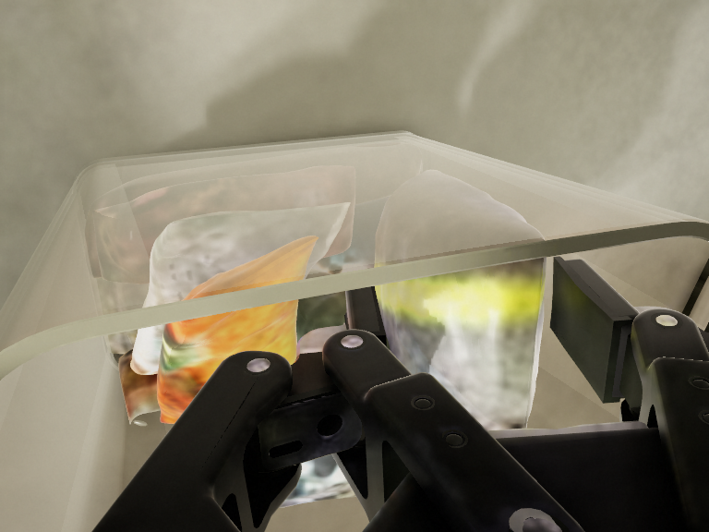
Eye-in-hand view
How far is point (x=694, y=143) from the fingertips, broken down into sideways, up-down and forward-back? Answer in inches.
Right by 5.9 inches, up by 0.4 inches, forward by 5.9 inches
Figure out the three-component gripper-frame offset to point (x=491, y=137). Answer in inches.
Right by 1.5 inches, up by 0.8 inches, forward by 4.6 inches
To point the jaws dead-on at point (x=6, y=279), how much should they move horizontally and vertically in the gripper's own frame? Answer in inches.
Left by 6.1 inches, down by 0.8 inches
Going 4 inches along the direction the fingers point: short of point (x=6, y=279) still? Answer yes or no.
No
